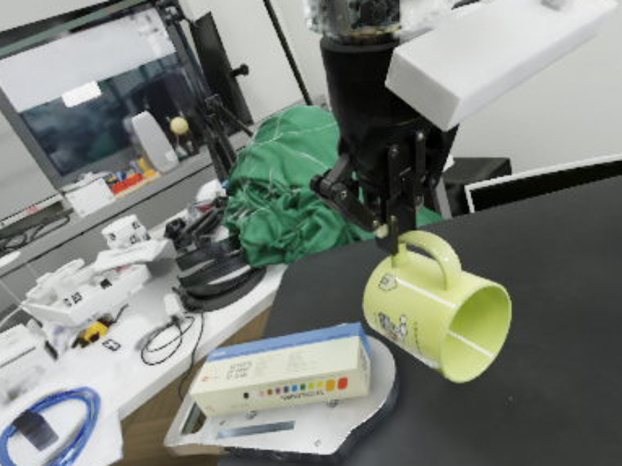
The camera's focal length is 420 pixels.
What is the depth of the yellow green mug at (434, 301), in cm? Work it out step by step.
True size ≈ 12.5 cm
Edge pixels: (379, 264), (501, 347)
Size in the image = √((501 − 379)² + (347 − 264)²) = 148 px
Distance from the camera = focal length × true size / size in the image = 420 × 12.5 / 148 = 35.5 cm
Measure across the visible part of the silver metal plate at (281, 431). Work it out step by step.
True size ≈ 28.4 cm
Edge pixels: (165, 436), (399, 391)
Size in the image = √((399 − 165)² + (436 − 391)²) = 238 px
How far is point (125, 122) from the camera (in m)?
1.97
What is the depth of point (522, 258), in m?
0.58
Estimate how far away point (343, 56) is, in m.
0.24
